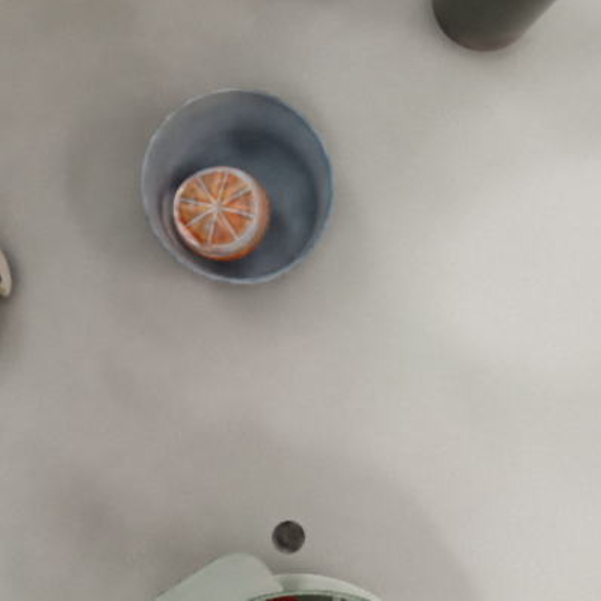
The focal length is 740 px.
(1) Is the halved orange located at [230, 210]'s width under 3 centimeters?
a) Yes b) No
Solution: b
